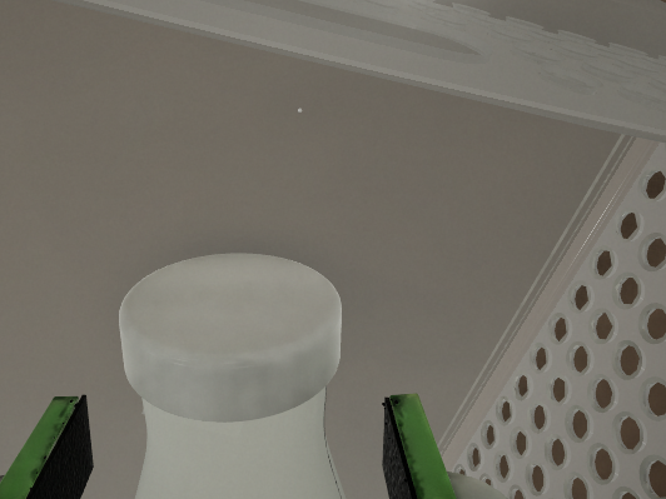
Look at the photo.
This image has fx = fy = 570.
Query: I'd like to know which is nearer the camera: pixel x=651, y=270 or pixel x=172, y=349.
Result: pixel x=172, y=349
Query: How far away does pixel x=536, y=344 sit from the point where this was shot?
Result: around 0.182 metres
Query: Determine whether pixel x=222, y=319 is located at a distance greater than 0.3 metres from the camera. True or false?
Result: false
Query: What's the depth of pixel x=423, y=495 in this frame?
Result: around 0.117 metres
